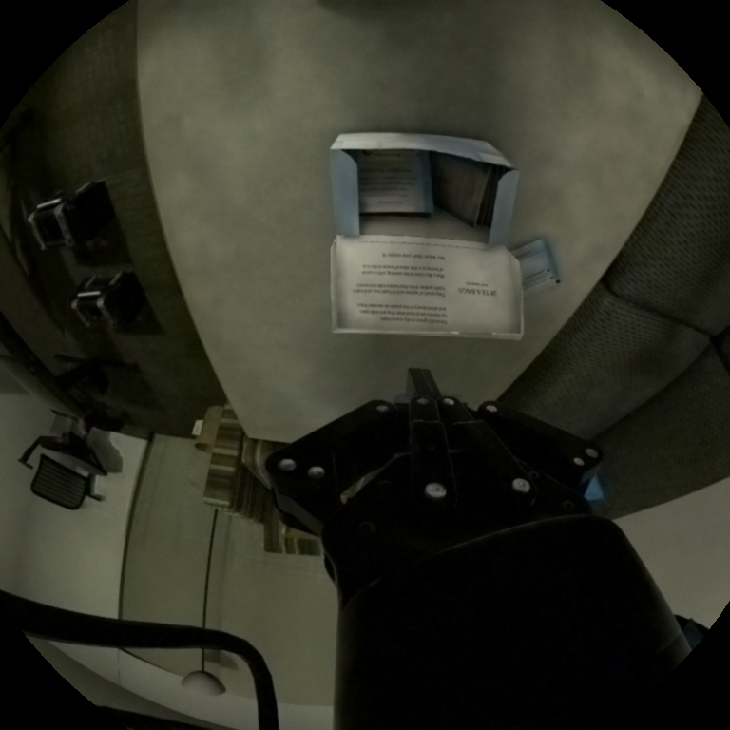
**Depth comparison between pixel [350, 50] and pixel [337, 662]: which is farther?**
Pixel [350, 50]

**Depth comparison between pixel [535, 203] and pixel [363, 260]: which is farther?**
Pixel [535, 203]

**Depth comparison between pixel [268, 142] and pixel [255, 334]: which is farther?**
Pixel [255, 334]

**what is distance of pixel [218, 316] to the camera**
38.7 centimeters

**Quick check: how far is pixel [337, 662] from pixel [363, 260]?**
21.5 centimeters

